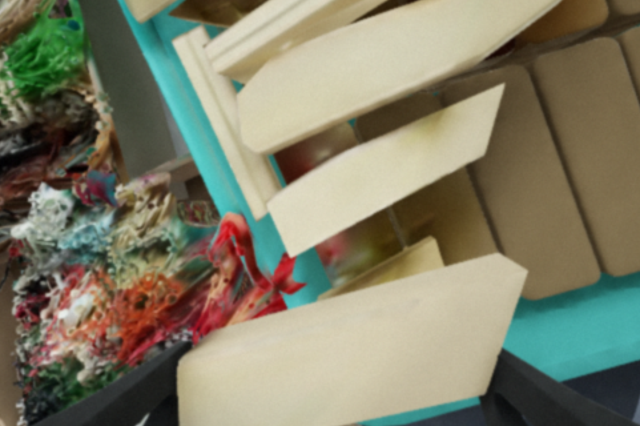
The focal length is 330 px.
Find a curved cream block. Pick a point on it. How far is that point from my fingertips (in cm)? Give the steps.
Where the fingertips would meet: at (333, 355), depth ≈ 10.4 cm
Curved cream block: at (379, 44), depth ≈ 13.8 cm
Forward = object depth − fingertip depth = 13.8 − 10.4 = 3.4 cm
Right of the fingertips ≈ 1.9 cm
Down from the fingertips ≈ -11.5 cm
Straight-line distance = √(forward² + right² + down²) = √(3.4² + 1.9² + (-11.5)²) = 12.1 cm
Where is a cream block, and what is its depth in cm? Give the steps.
Pixel: (358, 370)
Edges: (178, 407), (512, 317)
Span in pixels = √((512 − 178)² + (407 − 317)²) = 346 px
Physical span ≈ 9.5 cm
Distance from the camera = focal length × physical span ÷ span in pixels = 330 × 9.5 ÷ 346 = 9.1 cm
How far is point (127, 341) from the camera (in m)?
0.175
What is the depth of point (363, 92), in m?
0.141
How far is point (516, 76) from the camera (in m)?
0.185
